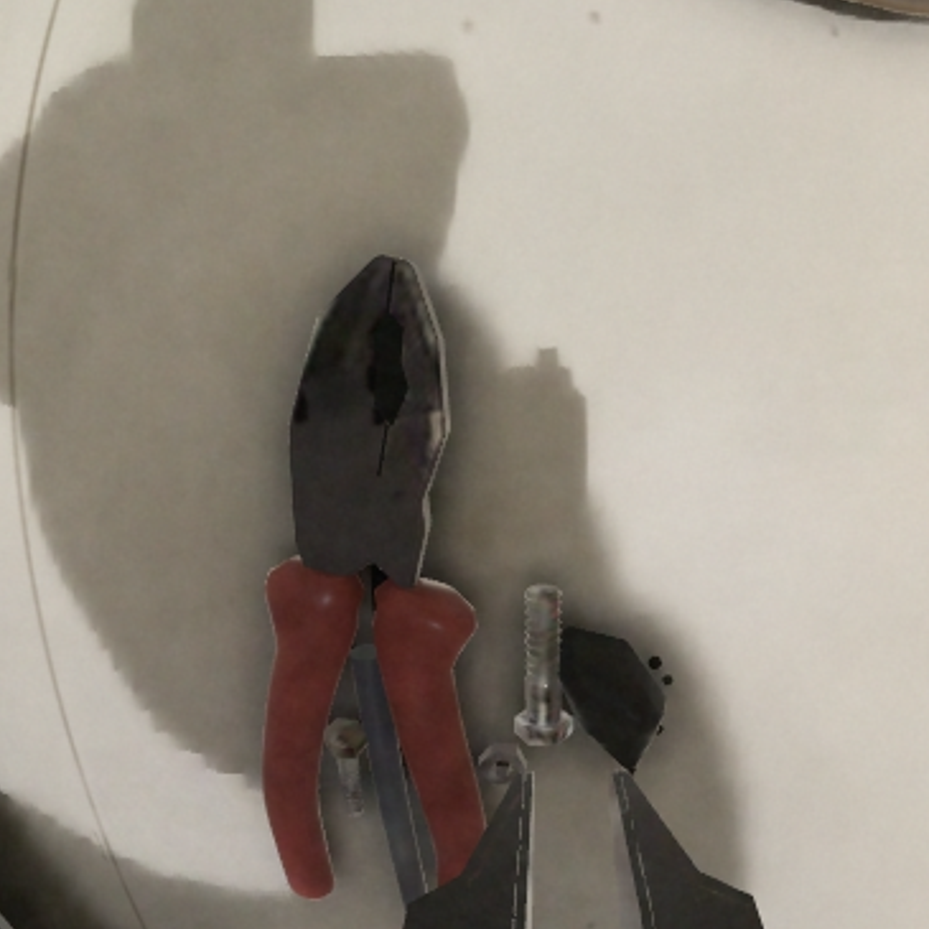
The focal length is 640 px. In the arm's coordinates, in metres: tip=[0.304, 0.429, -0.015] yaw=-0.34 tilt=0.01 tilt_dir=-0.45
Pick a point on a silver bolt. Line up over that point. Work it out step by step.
Silver bolt: pixel (545, 657)
Going straight down, the gripper lands at: (562, 636)
Gap right in the picture ~ -0.003 m
Gap up in the picture ~ -0.003 m
Picture right, in the arm's axes = (cos(yaw), sin(yaw)) = (cos(-0.34), sin(-0.34)) = (0.943, -0.333)
Picture up, in the arm's axes = (-sin(yaw), cos(yaw)) = (0.333, 0.943)
Move = gap right * picture right + gap up * picture up = -0.003 * (0.943, -0.333) + (-0.003) * (0.333, 0.943) = (-0.004, -0.002) m
Goal = tip + move = (0.304, 0.429) + (-0.004, -0.002) = (0.300, 0.427) m
Length of the move = sqrt((-0.004)**2 + (-0.002)**2) = 0.004 m
Lined up before the move (within 0.02 m)? 0.004 < 0.02, so yes
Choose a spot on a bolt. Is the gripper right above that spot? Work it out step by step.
Bolt: pixel (347, 741)
Going straight down, the gripper lands at: (562, 636)
Gap right in the picture ~ -0.051 m
Gap up in the picture ~ -0.026 m
Picture right, in the arm's axes = (cos(yaw), sin(yaw)) = (cos(-0.34), sin(-0.34)) = (0.943, -0.333)
Picture up, in the arm's axes = (-sin(yaw), cos(yaw)) = (0.333, 0.943)
Move = gap right * picture right + gap up * picture up = -0.051 * (0.943, -0.333) + (-0.026) * (0.333, 0.943) = (-0.057, -0.008) m
Goal = tip + move = (0.304, 0.429) + (-0.057, -0.008) = (0.247, 0.421) m
Length of the move = sqrt((-0.057)**2 + (-0.008)**2) = 0.058 m
Lined up (within 0.02 m)? 0.058 >= 0.02, so no
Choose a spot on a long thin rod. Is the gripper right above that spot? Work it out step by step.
Long thin rod: pixel (370, 673)
Going straight down, the gripper lands at: (562, 636)
Gap right in the picture ~ -0.044 m
Gap up in the picture ~ -0.008 m
Picture right, in the arm's axes = (cos(yaw), sin(yaw)) = (cos(-0.34), sin(-0.34)) = (0.943, -0.333)
Picture up, in the arm's axes = (-sin(yaw), cos(yaw)) = (0.333, 0.943)
Move = gap right * picture right + gap up * picture up = -0.044 * (0.943, -0.333) + (-0.008) * (0.333, 0.943) = (-0.044, 0.007) m
Goal = tip + move = (0.304, 0.429) + (-0.044, 0.007) = (0.260, 0.436) m
Length of the move = sqrt((-0.044)**2 + 0.007**2) = 0.045 m
Lined up (within 0.02 m)? 0.045 >= 0.02, so no
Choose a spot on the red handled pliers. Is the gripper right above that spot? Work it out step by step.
Red handled pliers: pixel (355, 472)
Going straight down, the gripper lands at: (562, 636)
Gap right in the picture ~ -0.042 m
Gap up in the picture ~ 0.039 m
Picture right, in the arm's axes = (cos(yaw), sin(yaw)) = (cos(-0.34), sin(-0.34)) = (0.943, -0.333)
Picture up, in the arm's axes = (-sin(yaw), cos(yaw)) = (0.333, 0.943)
Move = gap right * picture right + gap up * picture up = -0.042 * (0.943, -0.333) + 0.039 * (0.333, 0.943) = (-0.027, 0.051) m
Goal = tip + move = (0.304, 0.429) + (-0.027, 0.051) = (0.277, 0.480) m
Length of the move = sqrt((-0.027)**2 + 0.051**2) = 0.058 m
Lined up (within 0.02 m)? 0.058 >= 0.02, so no
